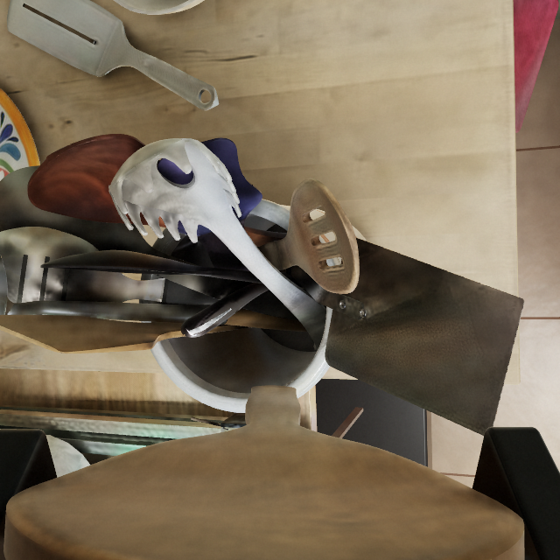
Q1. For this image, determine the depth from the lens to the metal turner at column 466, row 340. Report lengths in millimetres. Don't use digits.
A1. Three hundred eighteen millimetres.

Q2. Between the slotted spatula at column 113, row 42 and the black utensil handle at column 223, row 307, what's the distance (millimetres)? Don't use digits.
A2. Three hundred twenty-nine millimetres.

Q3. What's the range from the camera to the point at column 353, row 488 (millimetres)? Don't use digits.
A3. One hundred four millimetres.

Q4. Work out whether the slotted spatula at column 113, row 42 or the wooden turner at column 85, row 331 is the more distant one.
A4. The slotted spatula.

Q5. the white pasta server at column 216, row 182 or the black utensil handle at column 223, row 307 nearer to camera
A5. The white pasta server.

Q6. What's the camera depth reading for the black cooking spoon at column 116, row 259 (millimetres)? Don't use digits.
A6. Three hundred forty-nine millimetres.

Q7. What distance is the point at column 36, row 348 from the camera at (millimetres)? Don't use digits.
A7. Six hundred eighty millimetres.

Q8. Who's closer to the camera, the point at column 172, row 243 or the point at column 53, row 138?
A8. The point at column 172, row 243.

